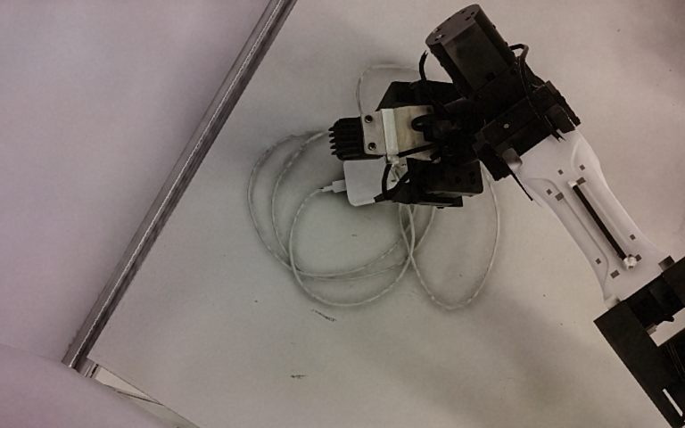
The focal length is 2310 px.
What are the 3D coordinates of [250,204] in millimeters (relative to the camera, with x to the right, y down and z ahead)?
(-89, -9, 2238)

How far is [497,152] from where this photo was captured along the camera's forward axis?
191.7 cm

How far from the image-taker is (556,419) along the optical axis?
7.007ft

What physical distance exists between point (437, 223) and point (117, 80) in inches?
13.45

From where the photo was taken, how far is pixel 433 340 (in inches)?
85.67

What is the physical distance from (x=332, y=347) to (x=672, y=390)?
478 millimetres

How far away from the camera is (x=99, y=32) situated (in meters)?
1.99

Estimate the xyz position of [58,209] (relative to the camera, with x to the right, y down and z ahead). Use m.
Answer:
(-0.258, -0.004, 2.099)

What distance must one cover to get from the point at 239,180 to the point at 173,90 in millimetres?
118

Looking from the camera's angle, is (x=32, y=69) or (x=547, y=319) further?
(x=547, y=319)

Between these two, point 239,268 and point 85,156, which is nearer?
point 85,156

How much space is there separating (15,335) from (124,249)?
17.2cm

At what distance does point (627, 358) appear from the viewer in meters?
1.78

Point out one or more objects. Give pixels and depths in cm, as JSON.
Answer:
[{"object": "long white cable", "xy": [401, 237], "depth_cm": 219.7}]

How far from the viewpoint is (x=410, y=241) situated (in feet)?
7.21

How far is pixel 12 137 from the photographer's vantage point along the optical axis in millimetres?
1948

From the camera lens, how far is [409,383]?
7.133 ft

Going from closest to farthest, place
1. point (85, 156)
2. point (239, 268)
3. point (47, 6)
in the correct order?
point (47, 6) → point (85, 156) → point (239, 268)
